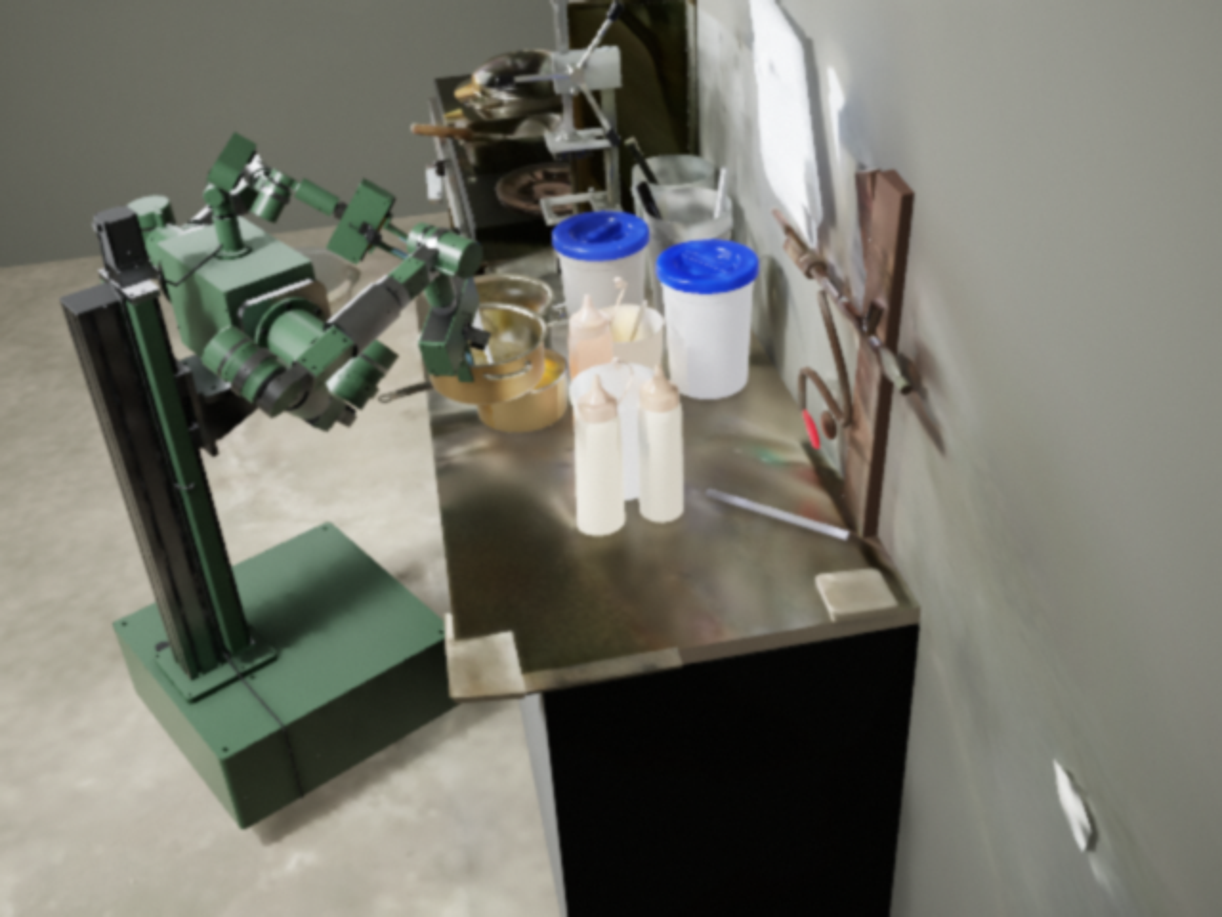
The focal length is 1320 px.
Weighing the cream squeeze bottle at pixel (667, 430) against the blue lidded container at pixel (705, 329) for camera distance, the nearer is the cream squeeze bottle.
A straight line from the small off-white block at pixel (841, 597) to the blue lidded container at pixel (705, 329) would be 2 feet long.
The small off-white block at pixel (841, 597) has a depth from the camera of 6 feet.
